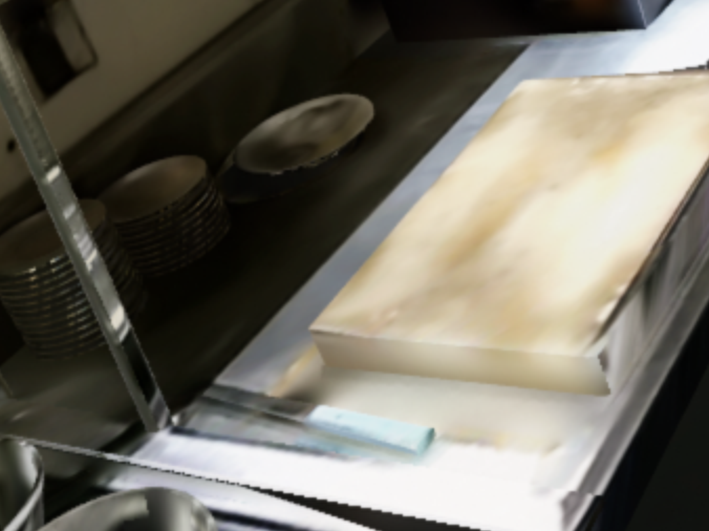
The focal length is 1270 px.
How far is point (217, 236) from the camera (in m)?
1.434
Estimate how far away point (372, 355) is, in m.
1.131
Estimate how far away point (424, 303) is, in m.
1.140
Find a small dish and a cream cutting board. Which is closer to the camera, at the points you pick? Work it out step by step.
Small dish: at (273, 143), depth ≈ 162.6 cm
Cream cutting board: at (565, 192), depth ≈ 123.7 cm
Comparison: 123.7 < 162.6
Closer to the camera: cream cutting board
